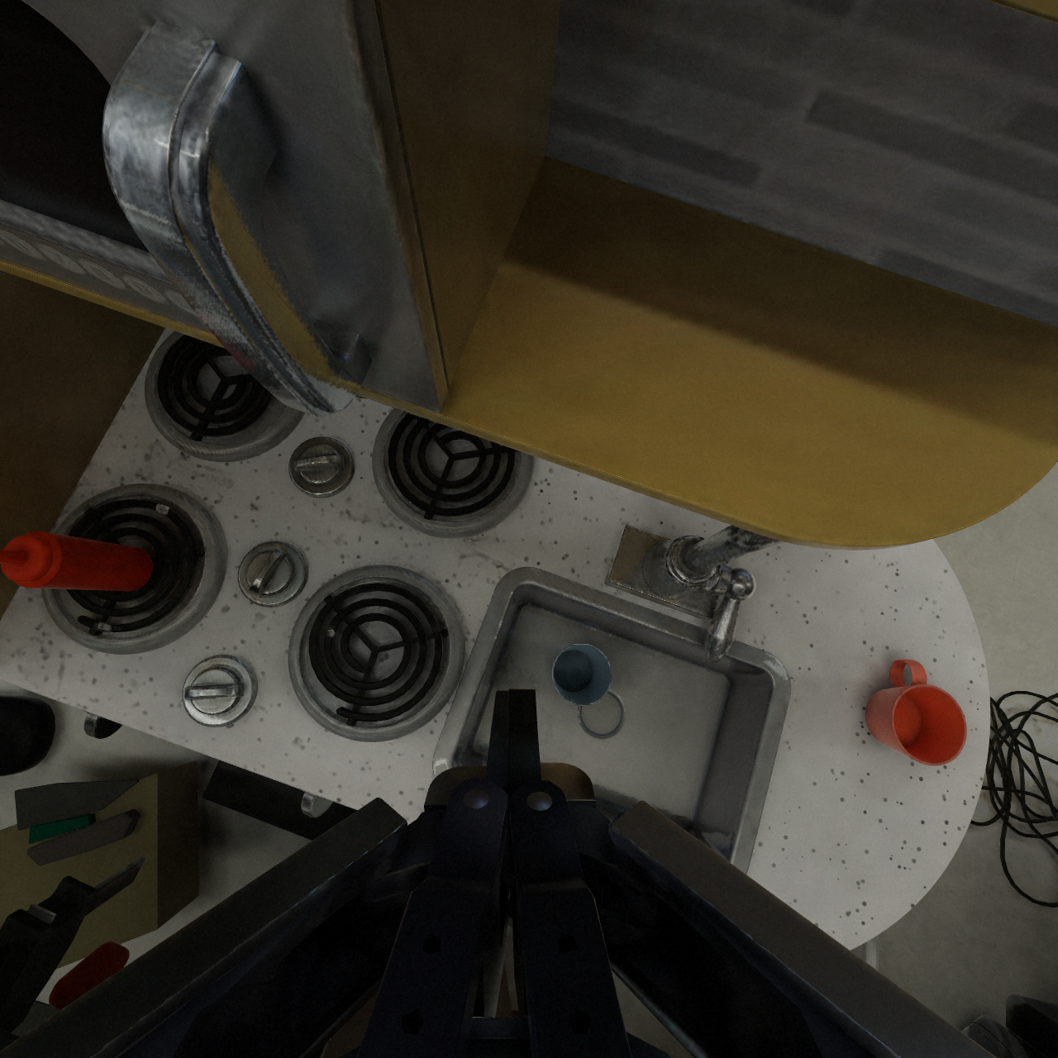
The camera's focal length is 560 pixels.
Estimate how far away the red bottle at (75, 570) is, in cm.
36.6
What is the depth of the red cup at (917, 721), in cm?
41.5
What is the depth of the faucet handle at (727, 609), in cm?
42.6
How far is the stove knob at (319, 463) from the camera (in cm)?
45.3
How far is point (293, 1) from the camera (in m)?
0.083
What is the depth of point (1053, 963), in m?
0.933
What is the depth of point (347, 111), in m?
0.099
